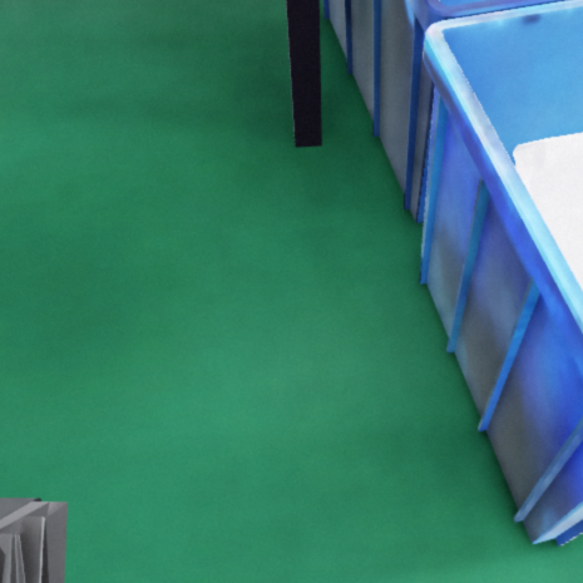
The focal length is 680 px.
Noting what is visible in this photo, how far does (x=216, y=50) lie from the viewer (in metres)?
1.01

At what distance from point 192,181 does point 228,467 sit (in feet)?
1.24

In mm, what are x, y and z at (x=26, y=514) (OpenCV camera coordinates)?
(-29, 25, 79)

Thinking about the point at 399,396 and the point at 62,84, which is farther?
the point at 62,84

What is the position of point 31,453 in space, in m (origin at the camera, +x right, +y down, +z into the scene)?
(-0.252, 0.158, 0.689)

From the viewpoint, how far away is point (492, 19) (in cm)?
53.8

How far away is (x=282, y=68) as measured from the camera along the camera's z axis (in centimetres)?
98.7

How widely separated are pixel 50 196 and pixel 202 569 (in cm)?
49.6

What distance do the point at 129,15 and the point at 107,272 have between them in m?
0.48

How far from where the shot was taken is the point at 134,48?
102.4 centimetres

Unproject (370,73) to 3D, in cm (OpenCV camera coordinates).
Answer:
(10.1, -27.8, 86.5)

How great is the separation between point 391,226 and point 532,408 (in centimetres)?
34.8

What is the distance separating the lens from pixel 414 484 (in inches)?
25.56

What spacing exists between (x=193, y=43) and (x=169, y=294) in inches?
17.45

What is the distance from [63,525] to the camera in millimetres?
84

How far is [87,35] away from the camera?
1044 mm

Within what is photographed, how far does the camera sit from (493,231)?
517mm

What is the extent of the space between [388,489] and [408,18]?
45.4 centimetres

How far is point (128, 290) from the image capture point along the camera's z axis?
0.79 meters
